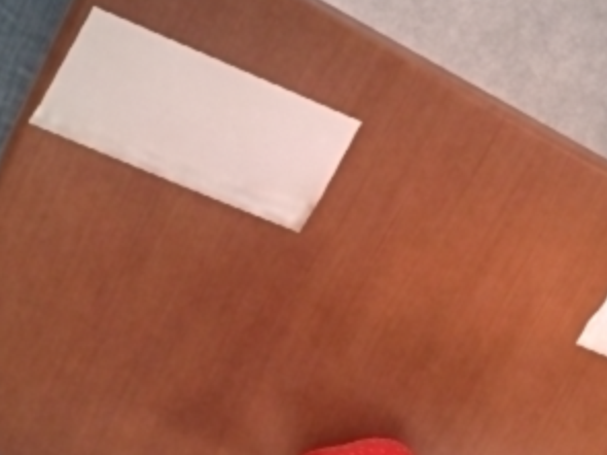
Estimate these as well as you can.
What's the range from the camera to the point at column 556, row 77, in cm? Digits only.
78.2

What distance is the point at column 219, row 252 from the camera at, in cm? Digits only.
17.0

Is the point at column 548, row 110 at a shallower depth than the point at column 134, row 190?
no

